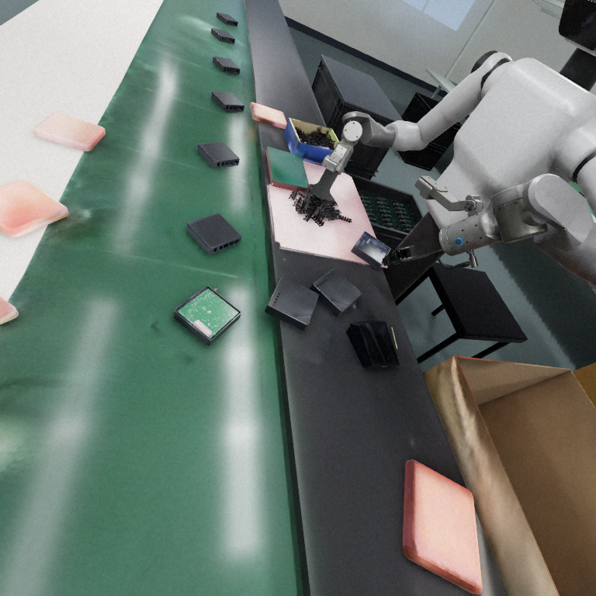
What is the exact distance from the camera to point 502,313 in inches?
64.63

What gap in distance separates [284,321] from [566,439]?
0.908 m

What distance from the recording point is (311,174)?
1.200 m

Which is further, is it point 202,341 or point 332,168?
point 332,168

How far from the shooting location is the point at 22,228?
65.5 centimetres

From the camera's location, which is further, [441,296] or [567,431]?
[441,296]

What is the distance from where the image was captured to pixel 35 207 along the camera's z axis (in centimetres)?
69.4

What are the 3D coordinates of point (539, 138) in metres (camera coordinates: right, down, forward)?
(0.495, -0.327, 0.610)

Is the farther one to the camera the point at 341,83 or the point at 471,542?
the point at 341,83

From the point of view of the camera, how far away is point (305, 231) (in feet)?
3.172

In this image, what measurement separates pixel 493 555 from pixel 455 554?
11.9 centimetres

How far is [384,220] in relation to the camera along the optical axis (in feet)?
5.266

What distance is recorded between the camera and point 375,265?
975 mm

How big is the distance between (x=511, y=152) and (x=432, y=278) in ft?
3.457

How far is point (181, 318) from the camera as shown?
665 mm

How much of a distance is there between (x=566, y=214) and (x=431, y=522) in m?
0.568

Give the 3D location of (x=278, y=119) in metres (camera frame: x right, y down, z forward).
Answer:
(-0.090, -0.810, 1.354)
